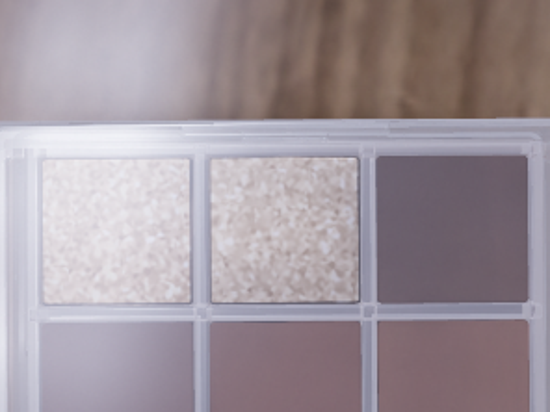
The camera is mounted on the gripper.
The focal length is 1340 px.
[request] distance from camera to the eyeshadow palette located at x=357, y=403? I need it in centimeters. Number only.
[reply] 14.9
[request] Quick one: depth of pixel x=52, y=75? I need it in centimeters. Number only.
[reply] 16.3
[request] does pixel x=45, y=45 sit further than 7 centimeters away from the lens
[reply] Yes
[request] Tell me if pixel x=64, y=97 is nearer to the camera than 7 centimeters.
[reply] No
[request] Can you tell how far pixel x=471, y=25 is from the camera? I need it in centimeters. Number only.
[reply] 16.2
[request] I need the actual distance from the eyeshadow palette located at x=357, y=403 to pixel x=188, y=84, not the on-screen one. I need it in centimeters. Number only.
[reply] 4.4
